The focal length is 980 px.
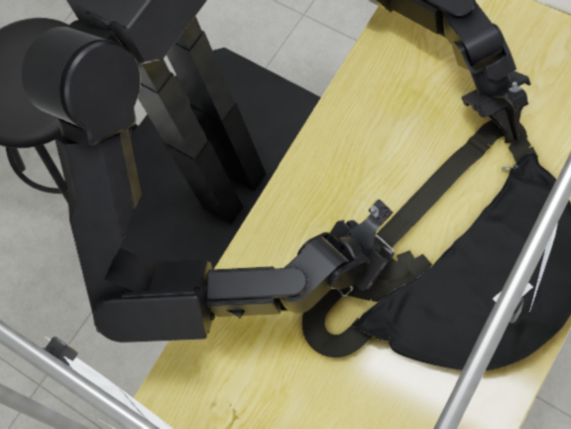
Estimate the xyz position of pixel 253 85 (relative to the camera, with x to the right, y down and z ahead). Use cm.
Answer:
(-7.7, -30.8, 234.6)

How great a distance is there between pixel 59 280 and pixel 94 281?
3.644ft

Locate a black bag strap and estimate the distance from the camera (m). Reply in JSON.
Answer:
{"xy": [467, 151], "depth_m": 1.658}

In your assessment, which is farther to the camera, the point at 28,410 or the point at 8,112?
the point at 8,112

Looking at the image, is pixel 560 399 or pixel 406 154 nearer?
pixel 406 154

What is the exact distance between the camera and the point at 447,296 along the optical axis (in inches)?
61.30

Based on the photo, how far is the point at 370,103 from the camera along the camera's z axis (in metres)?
1.72

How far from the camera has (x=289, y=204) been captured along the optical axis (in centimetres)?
167.7

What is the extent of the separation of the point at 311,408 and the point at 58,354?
36.87 inches

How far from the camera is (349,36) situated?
8.665 ft

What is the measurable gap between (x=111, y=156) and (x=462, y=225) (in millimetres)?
608

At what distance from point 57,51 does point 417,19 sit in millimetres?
659

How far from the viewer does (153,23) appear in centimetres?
129.6

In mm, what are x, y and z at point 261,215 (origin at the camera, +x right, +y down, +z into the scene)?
(-42, 3, 1677)

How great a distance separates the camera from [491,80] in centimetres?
158.3

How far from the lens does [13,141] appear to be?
2.15 m

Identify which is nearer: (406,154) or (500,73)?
(500,73)

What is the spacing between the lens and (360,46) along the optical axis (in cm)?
177.0
